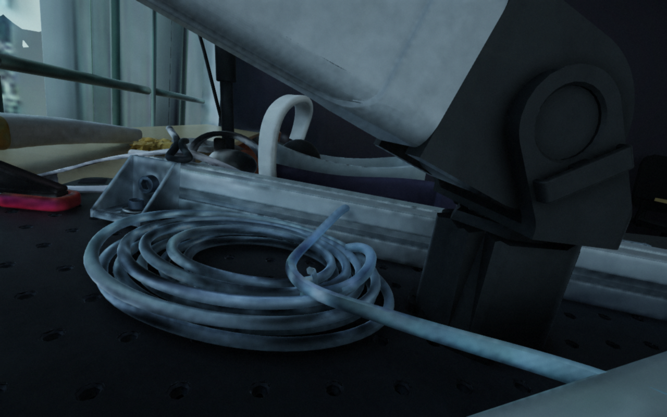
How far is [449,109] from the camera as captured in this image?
10.1 centimetres

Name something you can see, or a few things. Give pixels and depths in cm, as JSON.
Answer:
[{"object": "white roll", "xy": [31, 134], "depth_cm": 54.3}]

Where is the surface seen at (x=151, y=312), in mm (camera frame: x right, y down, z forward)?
(-67, 38, 115)

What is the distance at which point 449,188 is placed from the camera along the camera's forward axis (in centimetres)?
17.1

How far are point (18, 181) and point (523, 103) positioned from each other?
31.5 centimetres

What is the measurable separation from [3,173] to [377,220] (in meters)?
0.269

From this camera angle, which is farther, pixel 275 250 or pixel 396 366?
pixel 275 250

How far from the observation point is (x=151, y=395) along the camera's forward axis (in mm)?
97

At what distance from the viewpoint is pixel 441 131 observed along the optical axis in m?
0.103

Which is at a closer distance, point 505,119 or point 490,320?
point 505,119

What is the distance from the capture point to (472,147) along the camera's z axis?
0.106 meters

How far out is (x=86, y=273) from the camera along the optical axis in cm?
15.6

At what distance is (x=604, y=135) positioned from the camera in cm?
10.2

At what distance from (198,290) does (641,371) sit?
0.452 ft

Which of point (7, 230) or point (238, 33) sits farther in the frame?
point (7, 230)

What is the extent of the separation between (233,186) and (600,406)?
22.2 cm

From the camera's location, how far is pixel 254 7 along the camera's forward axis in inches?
3.76

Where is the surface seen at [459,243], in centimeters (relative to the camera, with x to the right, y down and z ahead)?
(5.6, 1.5, 13.8)
